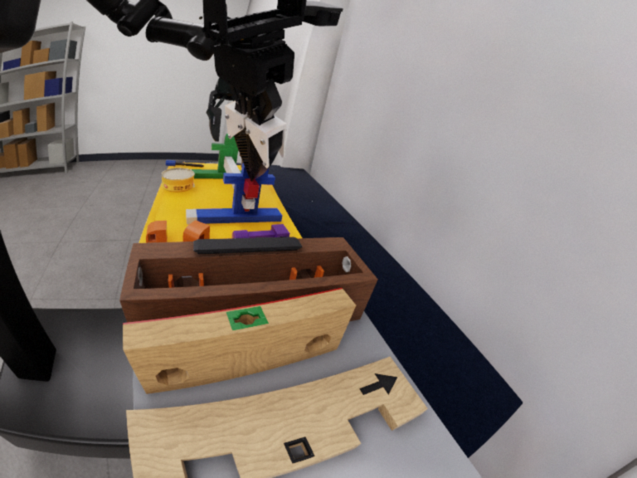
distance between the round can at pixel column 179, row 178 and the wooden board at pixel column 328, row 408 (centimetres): 50.6
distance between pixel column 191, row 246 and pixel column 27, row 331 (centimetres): 80.0
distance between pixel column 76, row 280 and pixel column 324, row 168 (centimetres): 157.6
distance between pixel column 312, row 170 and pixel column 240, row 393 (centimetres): 113.0
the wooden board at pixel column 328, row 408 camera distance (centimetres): 20.6
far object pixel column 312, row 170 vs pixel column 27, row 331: pixel column 312, row 170
